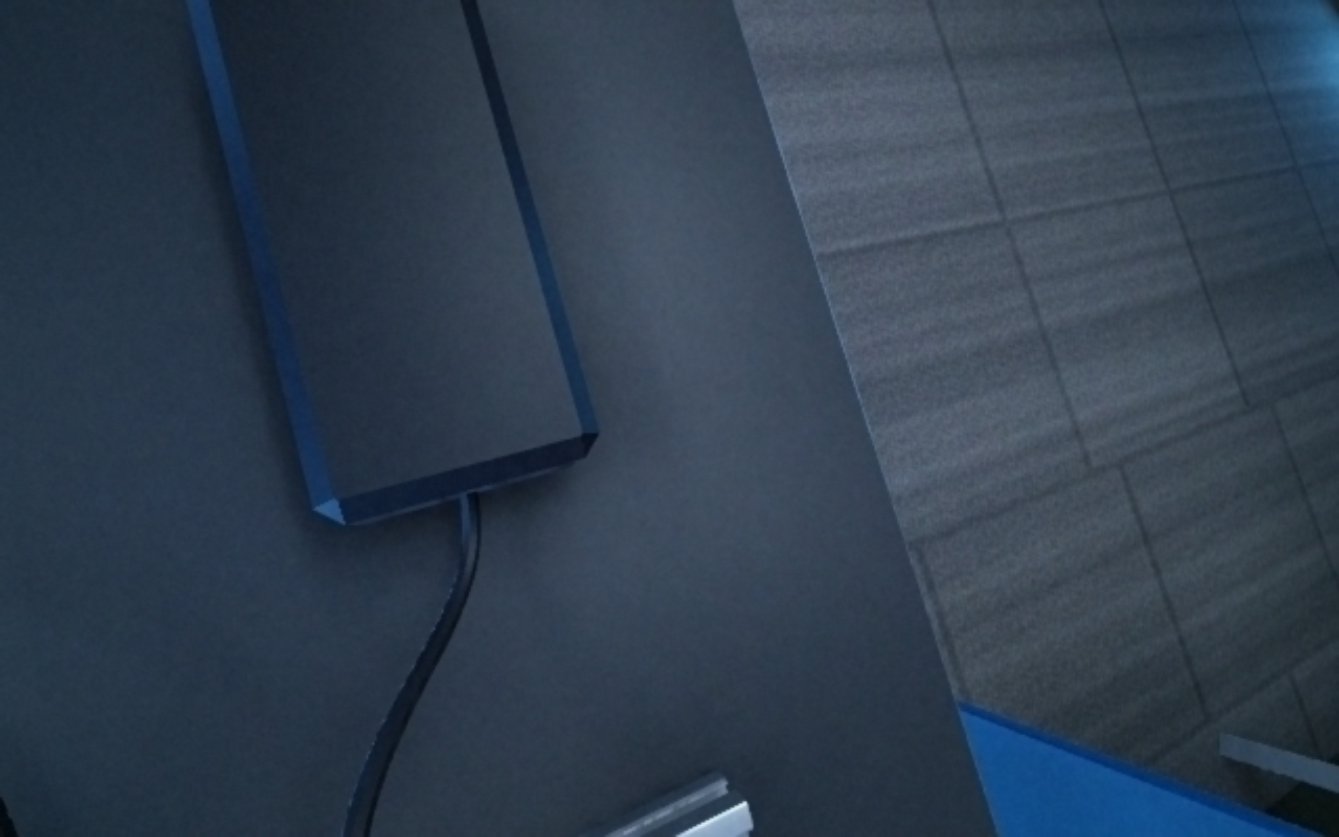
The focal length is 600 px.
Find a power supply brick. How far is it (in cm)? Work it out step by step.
Pixel: (415, 164)
Edge pixels: (253, 268), (533, 198)
Size in pixels = √((533 − 253)² + (268 − 198)²) = 289 px
True size ≈ 6.1 cm
Depth = focal length × true size ÷ size in pixels = 600 × 6.1 ÷ 289 = 12.7 cm
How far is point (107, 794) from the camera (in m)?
0.130
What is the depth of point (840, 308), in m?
1.016
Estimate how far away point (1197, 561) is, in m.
1.177
